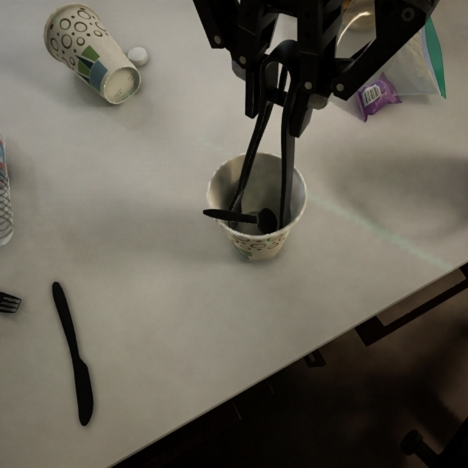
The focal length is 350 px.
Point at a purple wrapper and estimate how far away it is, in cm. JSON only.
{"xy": [369, 97], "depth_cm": 46.4}
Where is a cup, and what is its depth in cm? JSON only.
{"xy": [101, 54], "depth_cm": 44.9}
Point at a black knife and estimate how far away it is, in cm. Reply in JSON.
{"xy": [84, 409], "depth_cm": 35.0}
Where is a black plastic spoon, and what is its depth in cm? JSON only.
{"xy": [266, 223], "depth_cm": 39.5}
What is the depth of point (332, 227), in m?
0.412
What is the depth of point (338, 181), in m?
0.434
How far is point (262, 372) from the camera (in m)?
0.356
